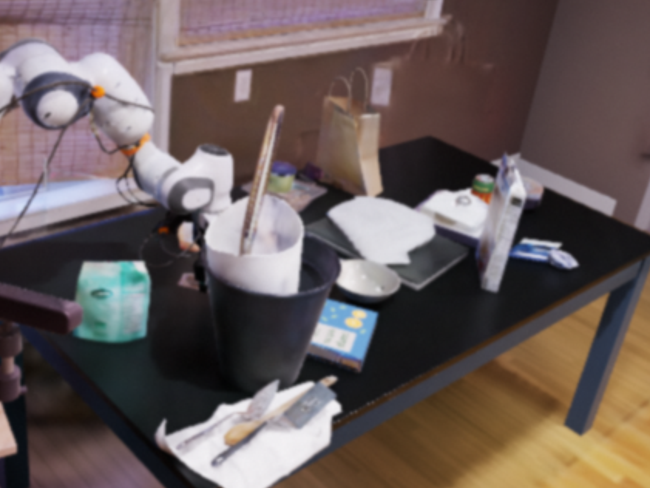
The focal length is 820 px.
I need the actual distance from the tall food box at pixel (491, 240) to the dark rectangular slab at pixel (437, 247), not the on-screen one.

0.6 feet

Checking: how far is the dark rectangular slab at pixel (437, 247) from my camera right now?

7.5 feet

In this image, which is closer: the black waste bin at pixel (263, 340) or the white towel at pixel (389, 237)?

the black waste bin

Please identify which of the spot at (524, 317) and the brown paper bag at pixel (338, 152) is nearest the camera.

the spot at (524, 317)

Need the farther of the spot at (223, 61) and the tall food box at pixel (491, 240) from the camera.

the spot at (223, 61)

